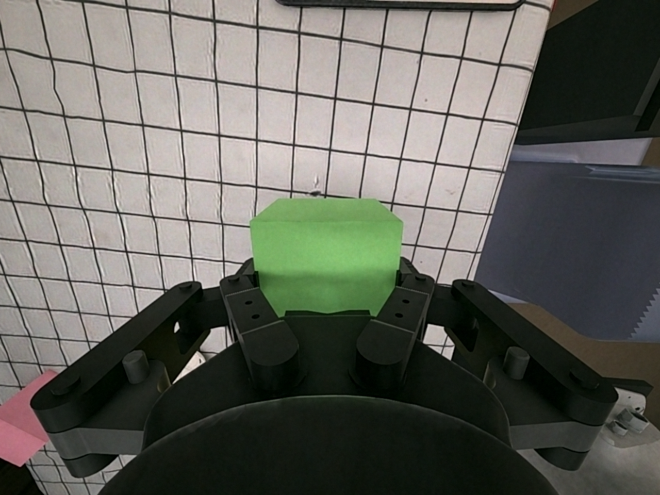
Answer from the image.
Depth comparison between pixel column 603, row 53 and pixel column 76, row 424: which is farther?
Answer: pixel column 603, row 53
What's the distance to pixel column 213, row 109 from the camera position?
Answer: 24.7 cm
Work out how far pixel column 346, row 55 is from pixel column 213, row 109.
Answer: 14.0 cm
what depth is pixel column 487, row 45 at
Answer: 23.2 cm
